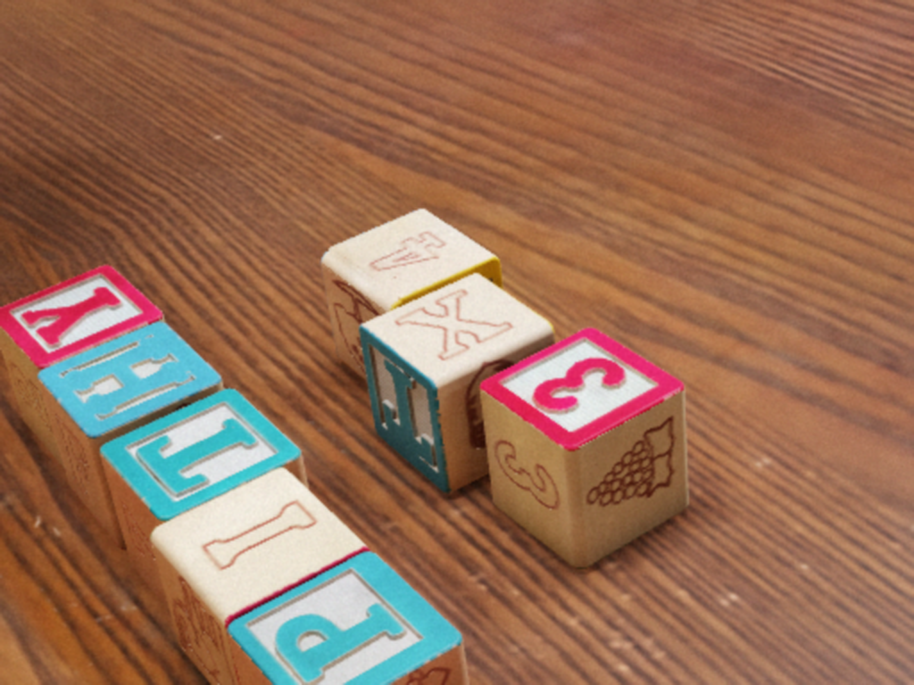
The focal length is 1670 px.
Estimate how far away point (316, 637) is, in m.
0.28
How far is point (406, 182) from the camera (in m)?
0.47
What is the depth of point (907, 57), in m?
0.50
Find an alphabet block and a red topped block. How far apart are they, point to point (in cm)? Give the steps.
Alphabet block: pixel (211, 580), depth ≈ 28.9 cm
Red topped block: pixel (545, 439), depth ≈ 31.3 cm
Gap across the image ≈ 6.3 cm
Depth gap = 31.3 - 28.9 = 2.4 cm
Total distance = sqrt(gap across the image^2 + depth gap^2) = sqrt(6.3^2 + 2.4^2) = 6.7 cm
